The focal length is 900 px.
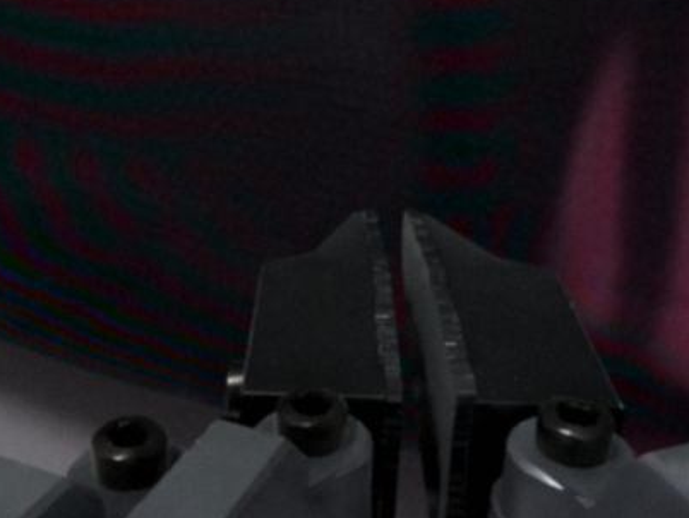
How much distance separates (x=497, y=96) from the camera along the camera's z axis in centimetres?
20.2

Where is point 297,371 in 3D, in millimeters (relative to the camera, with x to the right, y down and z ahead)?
(-4, 10, 77)

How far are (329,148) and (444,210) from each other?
29 mm

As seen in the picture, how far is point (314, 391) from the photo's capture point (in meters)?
0.067

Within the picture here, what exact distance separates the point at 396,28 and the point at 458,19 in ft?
0.046

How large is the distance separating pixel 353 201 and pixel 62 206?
73 mm

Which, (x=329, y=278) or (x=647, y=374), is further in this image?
(x=647, y=374)

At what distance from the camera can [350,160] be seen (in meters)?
0.202

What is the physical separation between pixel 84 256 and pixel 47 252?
0.011 m

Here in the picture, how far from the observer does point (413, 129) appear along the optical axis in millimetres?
201

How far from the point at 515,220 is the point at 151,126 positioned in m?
0.087

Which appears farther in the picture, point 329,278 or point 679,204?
point 679,204

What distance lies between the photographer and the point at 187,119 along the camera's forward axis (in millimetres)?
206

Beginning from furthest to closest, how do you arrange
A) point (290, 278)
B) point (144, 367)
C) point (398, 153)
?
1. point (144, 367)
2. point (398, 153)
3. point (290, 278)

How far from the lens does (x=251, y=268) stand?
0.211m

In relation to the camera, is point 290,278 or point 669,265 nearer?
point 290,278

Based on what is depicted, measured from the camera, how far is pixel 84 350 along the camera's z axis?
0.816 ft

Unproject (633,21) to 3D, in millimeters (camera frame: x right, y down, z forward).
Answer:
(66, -54, 208)

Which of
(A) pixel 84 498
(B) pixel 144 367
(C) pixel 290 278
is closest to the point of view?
(A) pixel 84 498

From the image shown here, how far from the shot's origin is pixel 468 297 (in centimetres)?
9.1

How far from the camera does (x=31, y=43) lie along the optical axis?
8.43 inches

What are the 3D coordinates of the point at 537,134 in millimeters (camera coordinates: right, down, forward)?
(43, -28, 204)
